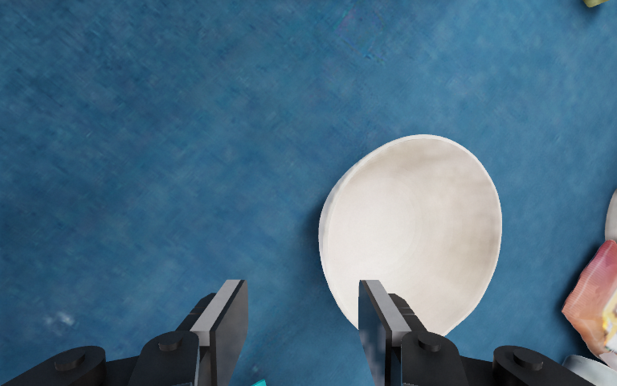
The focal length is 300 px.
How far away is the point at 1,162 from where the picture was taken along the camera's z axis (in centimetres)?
15.6

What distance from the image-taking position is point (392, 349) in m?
0.076

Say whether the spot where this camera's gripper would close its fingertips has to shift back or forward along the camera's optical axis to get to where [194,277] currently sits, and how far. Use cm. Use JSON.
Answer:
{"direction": "forward", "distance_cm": 8.0}

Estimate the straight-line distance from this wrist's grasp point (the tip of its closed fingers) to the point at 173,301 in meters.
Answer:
0.115

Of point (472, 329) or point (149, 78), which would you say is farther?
point (472, 329)

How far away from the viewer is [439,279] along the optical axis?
0.202 meters

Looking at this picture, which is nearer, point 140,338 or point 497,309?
point 140,338

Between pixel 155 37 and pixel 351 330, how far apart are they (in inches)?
9.09

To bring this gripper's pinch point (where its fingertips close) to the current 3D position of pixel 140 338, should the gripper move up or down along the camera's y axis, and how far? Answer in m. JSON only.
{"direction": "down", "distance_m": 0.045}

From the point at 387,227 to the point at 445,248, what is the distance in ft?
0.135

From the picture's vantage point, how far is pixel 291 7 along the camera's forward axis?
194 millimetres

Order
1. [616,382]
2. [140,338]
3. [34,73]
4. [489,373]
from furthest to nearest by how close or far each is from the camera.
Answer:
[616,382] → [140,338] → [34,73] → [489,373]

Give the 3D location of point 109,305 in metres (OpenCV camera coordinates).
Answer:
(-0.115, 0.066, 0.177)

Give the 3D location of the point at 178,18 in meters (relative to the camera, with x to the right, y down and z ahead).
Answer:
(-0.074, -0.100, 0.175)

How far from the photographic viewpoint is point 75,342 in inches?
6.82

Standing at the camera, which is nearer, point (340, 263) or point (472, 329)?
point (340, 263)

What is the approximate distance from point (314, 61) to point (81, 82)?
134 mm

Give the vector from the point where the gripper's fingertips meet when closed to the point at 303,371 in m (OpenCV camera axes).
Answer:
(-0.002, 0.085, 0.109)

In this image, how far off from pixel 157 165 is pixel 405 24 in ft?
0.637

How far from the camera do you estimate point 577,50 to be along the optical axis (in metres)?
0.274

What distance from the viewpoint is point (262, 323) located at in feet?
0.676

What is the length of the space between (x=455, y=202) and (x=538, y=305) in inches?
6.89

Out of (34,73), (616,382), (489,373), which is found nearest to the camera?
(489,373)

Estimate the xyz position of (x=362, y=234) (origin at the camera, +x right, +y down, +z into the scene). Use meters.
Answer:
(0.038, 0.029, 0.213)

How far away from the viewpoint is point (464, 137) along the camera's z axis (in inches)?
9.61

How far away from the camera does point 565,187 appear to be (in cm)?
28.5

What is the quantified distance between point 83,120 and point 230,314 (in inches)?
5.69
